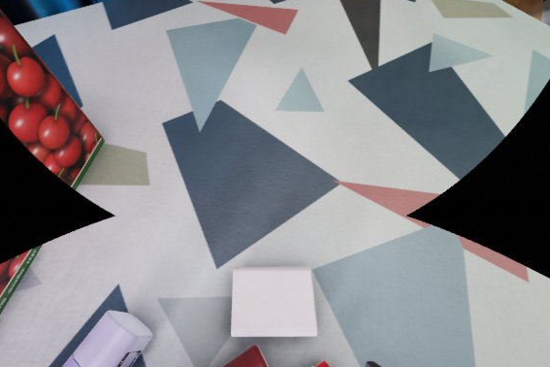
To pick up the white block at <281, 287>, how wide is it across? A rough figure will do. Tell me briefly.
Around 4 cm, I'd say.
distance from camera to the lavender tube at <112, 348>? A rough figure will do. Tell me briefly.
The depth is 13 cm.
